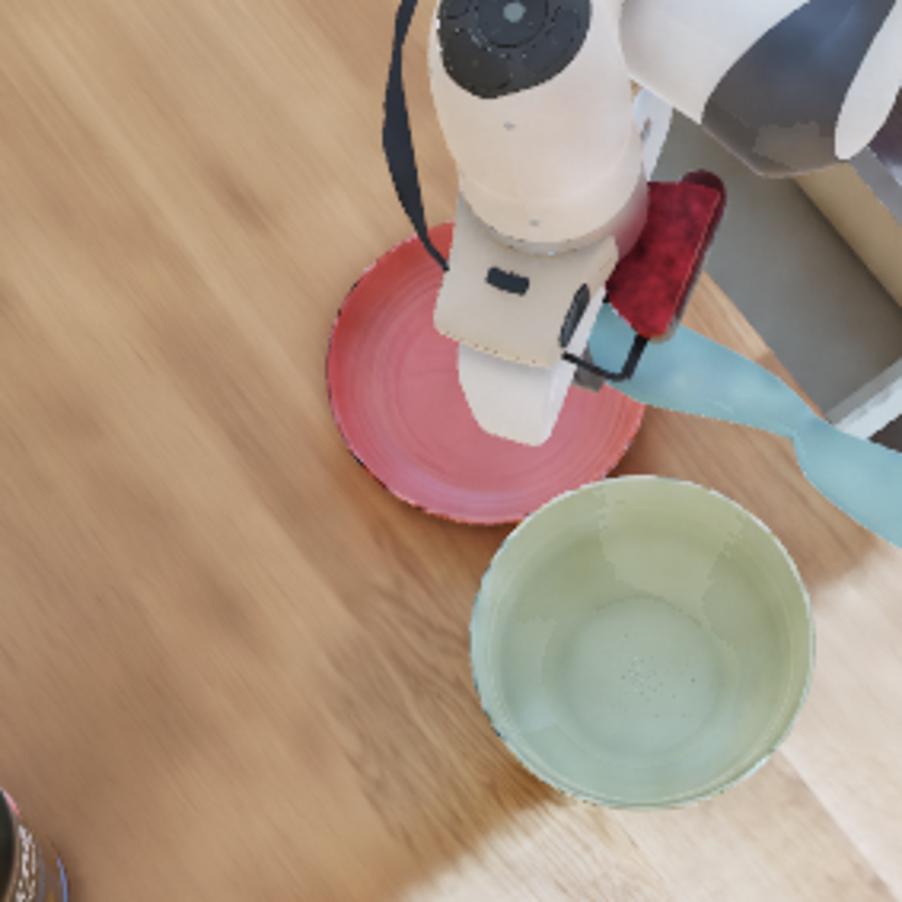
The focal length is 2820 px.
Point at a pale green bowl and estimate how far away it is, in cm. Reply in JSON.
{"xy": [584, 667], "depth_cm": 166.5}
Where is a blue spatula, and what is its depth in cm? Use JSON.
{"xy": [865, 470], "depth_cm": 150.5}
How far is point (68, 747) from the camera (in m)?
1.657
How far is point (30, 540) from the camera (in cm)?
168.9
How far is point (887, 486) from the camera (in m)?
1.502
